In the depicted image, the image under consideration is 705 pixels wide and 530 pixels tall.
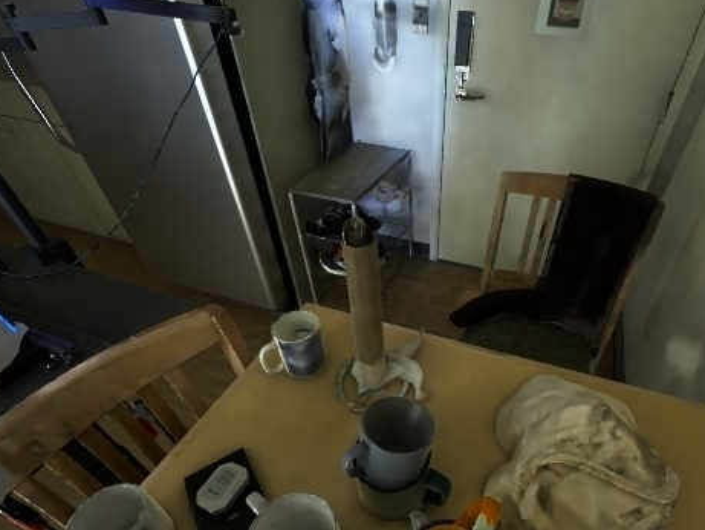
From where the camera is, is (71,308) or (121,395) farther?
(71,308)

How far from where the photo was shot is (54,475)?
1.453m

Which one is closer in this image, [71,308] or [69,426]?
[69,426]

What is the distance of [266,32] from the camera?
1.545 meters

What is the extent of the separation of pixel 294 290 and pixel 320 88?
0.889 metres

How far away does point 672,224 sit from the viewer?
4.221 feet

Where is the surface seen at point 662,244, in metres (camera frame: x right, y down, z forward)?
(1.242, -0.079, 1.323)

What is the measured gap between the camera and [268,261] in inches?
69.26

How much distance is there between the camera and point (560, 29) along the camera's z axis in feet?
4.793

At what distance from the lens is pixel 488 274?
1.235 m

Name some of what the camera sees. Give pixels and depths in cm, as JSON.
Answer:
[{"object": "cream cloth bag", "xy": [577, 500], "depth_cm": 36.3}, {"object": "chair", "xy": [32, 434], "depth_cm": 55.8}, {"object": "white mug", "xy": [132, 518], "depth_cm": 51.2}, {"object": "tall cardboard tube", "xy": [366, 276], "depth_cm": 50.1}]

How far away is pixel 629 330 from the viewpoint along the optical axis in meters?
1.429

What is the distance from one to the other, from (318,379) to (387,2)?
1.627m

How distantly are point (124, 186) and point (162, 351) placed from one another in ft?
4.549

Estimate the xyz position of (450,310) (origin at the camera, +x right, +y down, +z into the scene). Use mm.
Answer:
(536, 255, 1916)

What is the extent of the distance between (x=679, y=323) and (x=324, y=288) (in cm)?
164.2

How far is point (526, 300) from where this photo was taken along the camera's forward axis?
45.57 inches

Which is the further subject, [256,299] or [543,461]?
[256,299]
